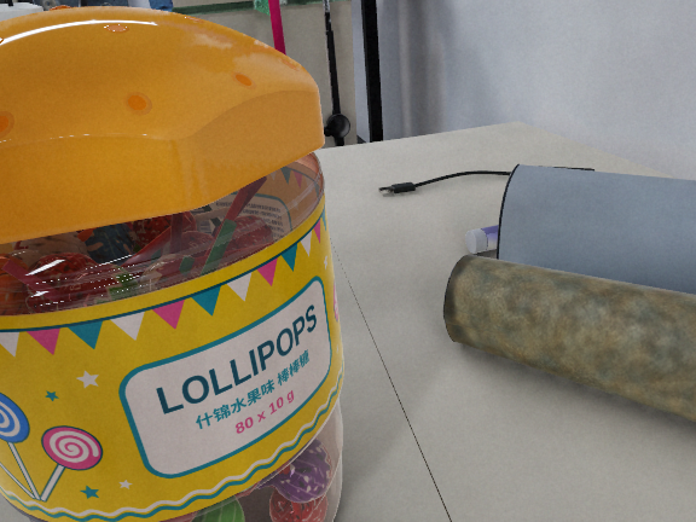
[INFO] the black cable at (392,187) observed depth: 62.6 centimeters.
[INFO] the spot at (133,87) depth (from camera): 11.5 centimeters.
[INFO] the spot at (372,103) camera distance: 161.5 centimeters.
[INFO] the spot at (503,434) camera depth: 28.0 centimeters.
